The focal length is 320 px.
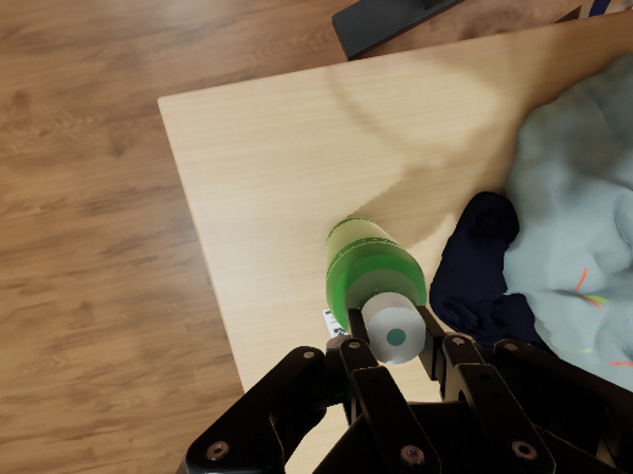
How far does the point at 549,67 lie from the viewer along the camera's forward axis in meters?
0.31

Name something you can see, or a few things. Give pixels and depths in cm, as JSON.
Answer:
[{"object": "green bottle", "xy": [379, 266], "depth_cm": 17.5}]

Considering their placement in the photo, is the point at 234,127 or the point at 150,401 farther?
the point at 150,401

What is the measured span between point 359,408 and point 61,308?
3.347 ft

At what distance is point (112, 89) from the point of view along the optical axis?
759 millimetres

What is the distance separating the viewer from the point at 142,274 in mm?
831

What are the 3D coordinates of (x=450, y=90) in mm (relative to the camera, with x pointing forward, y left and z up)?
(317, -135, 141)

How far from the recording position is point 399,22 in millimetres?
638

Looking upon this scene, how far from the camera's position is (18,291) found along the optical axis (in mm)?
848

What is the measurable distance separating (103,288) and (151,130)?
0.42 meters

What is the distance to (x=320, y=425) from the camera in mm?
387

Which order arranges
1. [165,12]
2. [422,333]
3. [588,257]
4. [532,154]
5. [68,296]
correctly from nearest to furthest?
1. [422,333]
2. [588,257]
3. [532,154]
4. [165,12]
5. [68,296]

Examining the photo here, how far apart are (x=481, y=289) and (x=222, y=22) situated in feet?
2.46

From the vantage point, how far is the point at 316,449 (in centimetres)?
39.4

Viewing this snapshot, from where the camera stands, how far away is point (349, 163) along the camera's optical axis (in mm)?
332

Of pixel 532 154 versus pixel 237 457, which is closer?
pixel 237 457

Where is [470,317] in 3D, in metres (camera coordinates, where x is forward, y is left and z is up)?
(0.329, -0.171, -0.091)

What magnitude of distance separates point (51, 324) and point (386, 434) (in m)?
1.08
